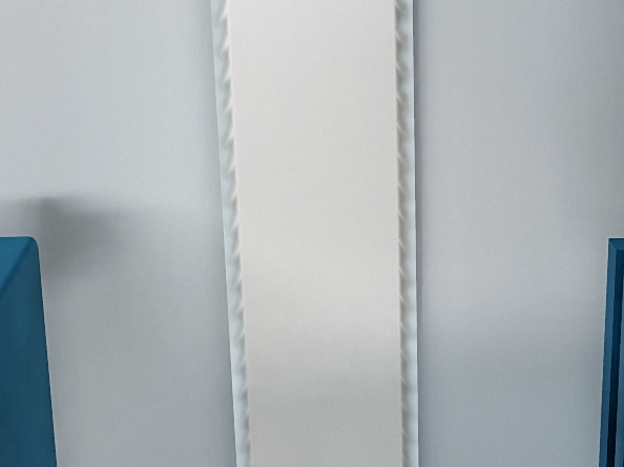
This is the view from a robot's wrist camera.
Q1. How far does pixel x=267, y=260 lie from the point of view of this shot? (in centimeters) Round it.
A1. 9 cm

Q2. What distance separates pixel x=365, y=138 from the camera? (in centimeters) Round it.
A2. 9 cm

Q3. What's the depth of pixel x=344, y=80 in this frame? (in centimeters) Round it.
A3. 9 cm

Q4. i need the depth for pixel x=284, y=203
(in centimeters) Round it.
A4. 9 cm

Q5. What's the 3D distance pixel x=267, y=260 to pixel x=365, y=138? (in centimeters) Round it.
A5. 1 cm

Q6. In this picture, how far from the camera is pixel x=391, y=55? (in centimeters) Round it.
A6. 9 cm

